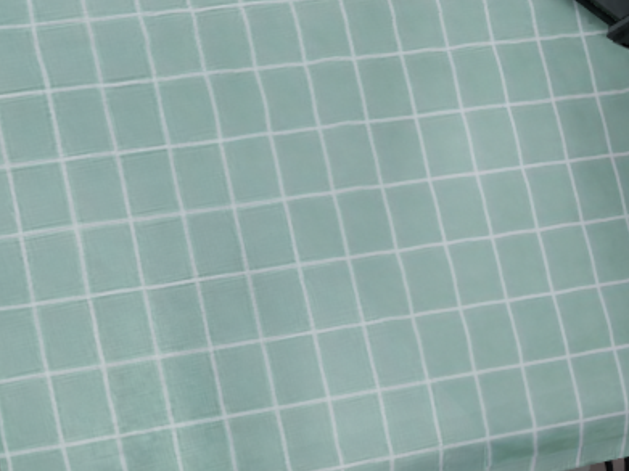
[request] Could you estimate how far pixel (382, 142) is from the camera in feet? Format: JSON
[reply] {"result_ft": 5.7}
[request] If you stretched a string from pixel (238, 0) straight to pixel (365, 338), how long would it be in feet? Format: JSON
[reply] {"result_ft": 0.8}
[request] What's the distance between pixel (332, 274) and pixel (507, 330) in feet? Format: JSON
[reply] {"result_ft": 0.5}
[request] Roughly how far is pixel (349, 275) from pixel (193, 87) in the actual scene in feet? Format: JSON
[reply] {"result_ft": 0.6}
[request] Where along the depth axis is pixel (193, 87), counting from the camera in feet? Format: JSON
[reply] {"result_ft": 5.6}
